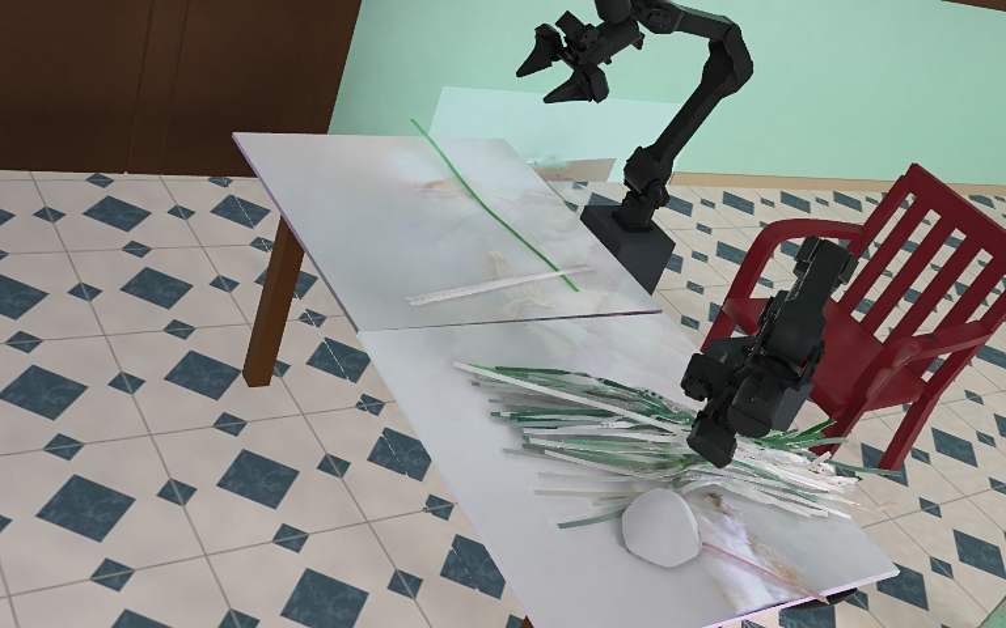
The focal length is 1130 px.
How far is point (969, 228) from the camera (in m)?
2.571
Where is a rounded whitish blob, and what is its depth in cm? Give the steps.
Pixel: (659, 517)
Edges: (641, 494), (677, 565)
Apparent size = sqrt((677 - 641)^2 + (565 - 494)^2) = 80 px
Physical size: about 10.9 cm
Depth = focal length * physical size / apparent size = 1130 * 10.9 / 80 = 154.0 cm
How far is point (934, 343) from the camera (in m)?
2.368
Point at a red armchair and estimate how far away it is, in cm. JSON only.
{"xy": [865, 378], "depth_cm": 239.2}
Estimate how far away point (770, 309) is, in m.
1.868
